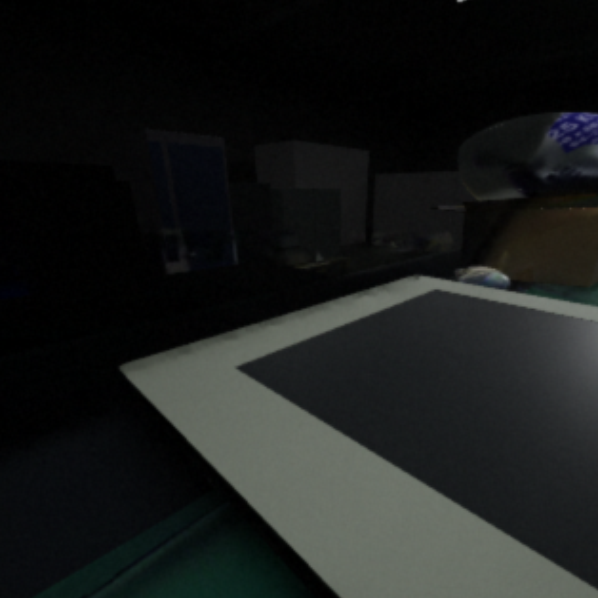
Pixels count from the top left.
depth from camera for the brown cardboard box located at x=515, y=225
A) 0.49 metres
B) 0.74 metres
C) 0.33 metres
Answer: B) 0.74 metres
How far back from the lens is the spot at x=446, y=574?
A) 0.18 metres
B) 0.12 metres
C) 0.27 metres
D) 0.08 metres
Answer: B) 0.12 metres
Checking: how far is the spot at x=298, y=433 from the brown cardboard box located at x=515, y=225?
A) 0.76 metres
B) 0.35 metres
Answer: A) 0.76 metres
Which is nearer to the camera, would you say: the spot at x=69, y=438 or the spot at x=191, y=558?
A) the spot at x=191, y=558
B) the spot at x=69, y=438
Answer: A) the spot at x=191, y=558
